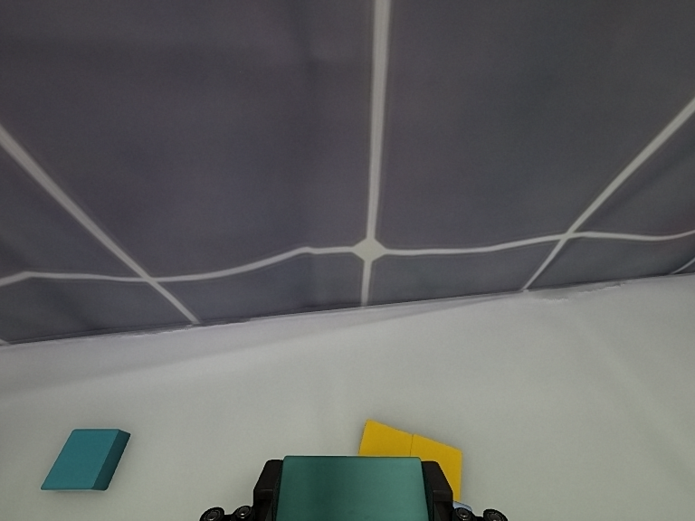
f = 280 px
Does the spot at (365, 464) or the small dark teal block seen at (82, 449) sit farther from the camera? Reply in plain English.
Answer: That would be the small dark teal block seen at (82, 449).
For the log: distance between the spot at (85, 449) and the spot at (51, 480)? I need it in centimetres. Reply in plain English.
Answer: About 1.9 centimetres.
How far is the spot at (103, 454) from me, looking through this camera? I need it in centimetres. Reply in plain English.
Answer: About 17.3 centimetres.
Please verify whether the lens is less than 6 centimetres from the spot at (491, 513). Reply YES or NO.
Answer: NO
